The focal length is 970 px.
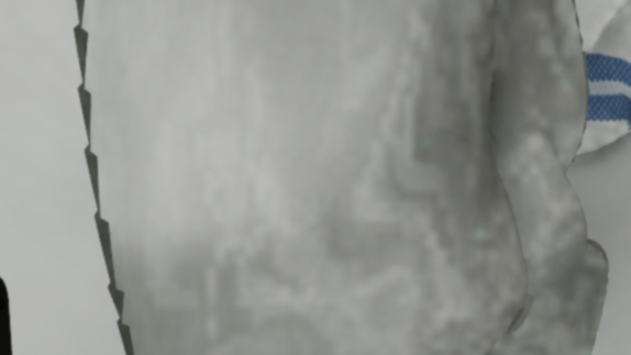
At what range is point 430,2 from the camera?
0.106 m

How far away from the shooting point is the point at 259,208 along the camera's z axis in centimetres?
10.9

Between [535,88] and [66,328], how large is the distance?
0.293m

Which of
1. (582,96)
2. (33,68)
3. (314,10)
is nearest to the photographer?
(314,10)

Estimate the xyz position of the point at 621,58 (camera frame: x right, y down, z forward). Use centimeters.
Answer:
(11.4, -4.4, 36.3)

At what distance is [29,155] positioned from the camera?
0.375 metres

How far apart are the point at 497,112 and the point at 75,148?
267 millimetres

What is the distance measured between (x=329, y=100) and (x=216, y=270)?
24 millimetres

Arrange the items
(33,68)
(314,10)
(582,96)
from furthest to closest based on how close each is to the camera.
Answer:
(33,68)
(582,96)
(314,10)

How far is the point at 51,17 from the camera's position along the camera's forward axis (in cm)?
36.1

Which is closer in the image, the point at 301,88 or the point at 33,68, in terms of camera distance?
the point at 301,88

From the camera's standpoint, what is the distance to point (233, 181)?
0.108m

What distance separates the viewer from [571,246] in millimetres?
153

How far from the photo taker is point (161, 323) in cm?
12.1

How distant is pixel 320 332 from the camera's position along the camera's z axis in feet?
0.375

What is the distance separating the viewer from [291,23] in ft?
0.340

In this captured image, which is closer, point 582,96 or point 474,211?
point 474,211

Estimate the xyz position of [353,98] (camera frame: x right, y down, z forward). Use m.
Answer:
(0.004, -0.009, 0.107)

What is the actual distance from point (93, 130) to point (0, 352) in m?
0.029

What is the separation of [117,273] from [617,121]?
0.892ft

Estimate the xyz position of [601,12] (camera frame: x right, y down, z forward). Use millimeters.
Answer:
(100, -58, 340)

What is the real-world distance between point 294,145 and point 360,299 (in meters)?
0.021

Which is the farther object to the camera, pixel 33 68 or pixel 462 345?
pixel 33 68
